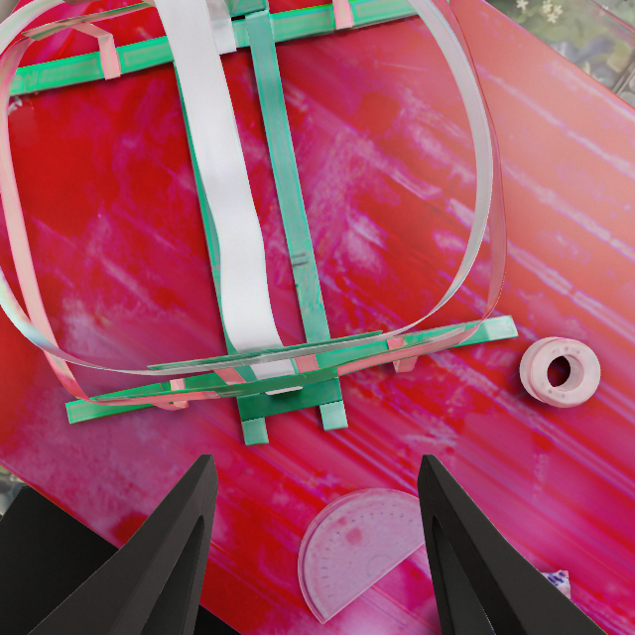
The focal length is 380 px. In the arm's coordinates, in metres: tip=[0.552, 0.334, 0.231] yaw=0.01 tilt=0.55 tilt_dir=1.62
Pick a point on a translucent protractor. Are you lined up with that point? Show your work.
Translucent protractor: pixel (331, 540)
Where the gripper would land: (322, 379)
Gap right in the image ≈ 0.006 m
Gap up in the image ≈ -0.105 m
Image right, in the arm's axes = (cos(yaw), sin(yaw)) = (cos(0.01), sin(0.01)) = (1.000, 0.010)
Image up, in the arm's axes = (-sin(yaw), cos(yaw)) = (-0.010, 1.000)
Move = gap right × image right + gap up × image up = 0.006 × (1.000, 0.010) + (-0.105) × (-0.010, 1.000) = (0.007, -0.105) m
Goal = tip + move = (0.552, 0.334) + (0.007, -0.105) = (0.559, 0.229) m
Distance to move = √(0.007² + (-0.105)²) = 0.105 m
Lined up (within 0.02 m)? 0.105 ≥ 0.02, so no
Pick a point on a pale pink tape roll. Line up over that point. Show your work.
Pale pink tape roll: pixel (561, 396)
Where the gripper would land: (322, 379)
Gap right in the image ≈ 0.145 m
Gap up in the image ≈ -0.007 m
Image right, in the arm's axes = (cos(yaw), sin(yaw)) = (cos(0.01), sin(0.01)) = (1.000, 0.010)
Image up, in the arm's axes = (-sin(yaw), cos(yaw)) = (-0.010, 1.000)
Move = gap right × image right + gap up × image up = 0.145 × (1.000, 0.010) + (-0.007) × (-0.010, 1.000) = (0.145, -0.006) m
Goal = tip + move = (0.552, 0.334) + (0.145, -0.006) = (0.697, 0.328) m
Distance to move = √(0.145² + (-0.006)²) = 0.145 m
Lined up to begin with (within 0.02 m)? 0.145 ≥ 0.02, so no
